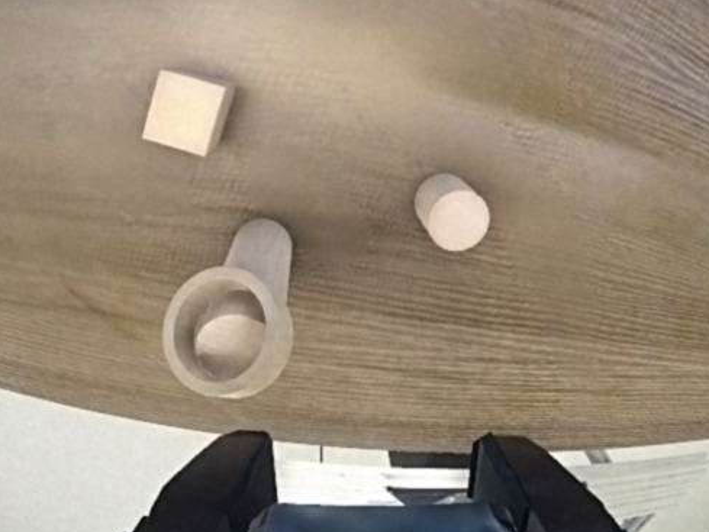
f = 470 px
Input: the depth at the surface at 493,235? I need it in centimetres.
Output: 24.0 cm.
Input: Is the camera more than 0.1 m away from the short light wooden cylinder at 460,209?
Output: Yes.
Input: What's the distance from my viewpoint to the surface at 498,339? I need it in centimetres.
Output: Approximately 27.0 cm.
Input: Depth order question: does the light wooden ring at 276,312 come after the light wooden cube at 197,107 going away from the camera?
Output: No.
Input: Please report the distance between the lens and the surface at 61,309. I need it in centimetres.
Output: The surface at 61,309 sits about 23.7 cm away.
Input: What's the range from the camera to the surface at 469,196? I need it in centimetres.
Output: I'd say 19.7 cm.
